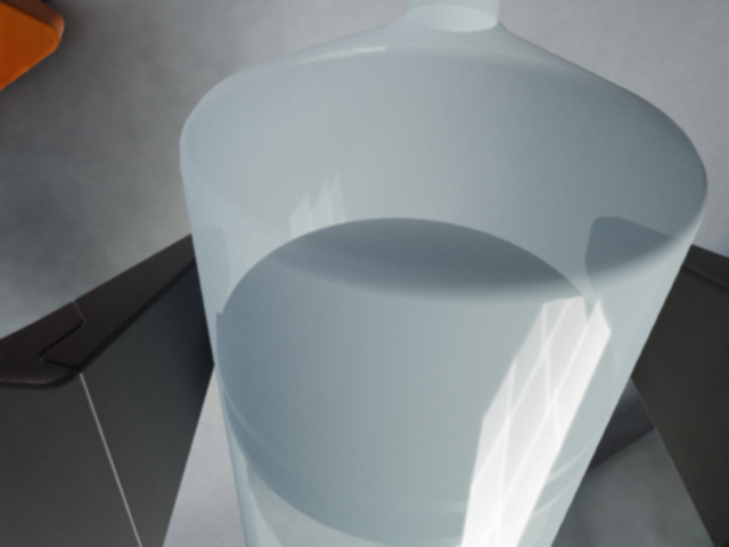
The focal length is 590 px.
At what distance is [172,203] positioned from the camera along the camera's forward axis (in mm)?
219

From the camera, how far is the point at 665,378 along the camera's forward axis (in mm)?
90

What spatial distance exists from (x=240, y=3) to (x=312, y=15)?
0.022m

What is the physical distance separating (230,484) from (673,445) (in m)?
0.309

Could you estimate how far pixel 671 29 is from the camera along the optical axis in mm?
223

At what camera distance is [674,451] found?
8.9 centimetres

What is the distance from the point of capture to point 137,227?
0.727 feet

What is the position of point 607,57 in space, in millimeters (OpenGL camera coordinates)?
(92, 81, -224)

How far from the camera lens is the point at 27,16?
15.5cm

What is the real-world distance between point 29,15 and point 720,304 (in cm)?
17.1

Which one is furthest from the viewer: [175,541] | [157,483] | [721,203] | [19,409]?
[175,541]

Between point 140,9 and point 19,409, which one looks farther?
point 140,9

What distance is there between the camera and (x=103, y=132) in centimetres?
19.5

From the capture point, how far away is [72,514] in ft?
0.198

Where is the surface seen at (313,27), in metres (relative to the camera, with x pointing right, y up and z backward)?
(-0.016, 0.078, -0.190)

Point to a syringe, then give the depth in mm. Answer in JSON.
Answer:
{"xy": [453, 184], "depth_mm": 58}

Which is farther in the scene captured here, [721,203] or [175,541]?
[175,541]

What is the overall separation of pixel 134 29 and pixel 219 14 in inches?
0.99
